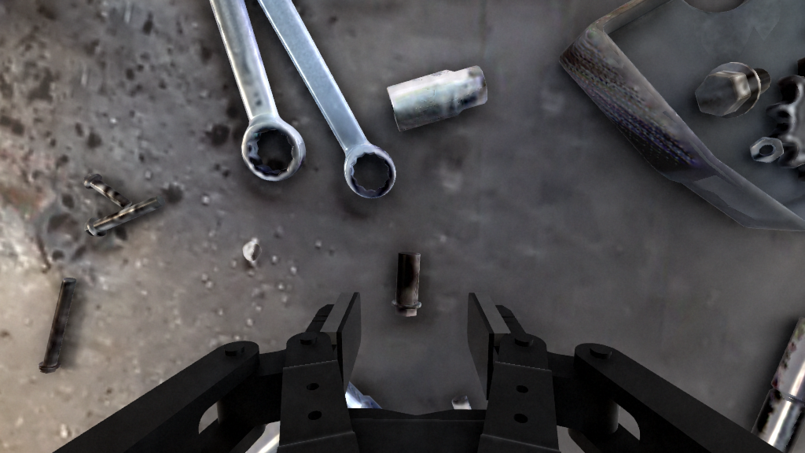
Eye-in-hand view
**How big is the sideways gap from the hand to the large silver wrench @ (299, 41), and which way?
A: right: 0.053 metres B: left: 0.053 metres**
B

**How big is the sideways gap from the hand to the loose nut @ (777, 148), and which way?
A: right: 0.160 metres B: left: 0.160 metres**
A

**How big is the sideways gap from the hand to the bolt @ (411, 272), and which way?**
Left: 0.001 metres

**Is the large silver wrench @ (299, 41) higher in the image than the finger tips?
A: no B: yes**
B

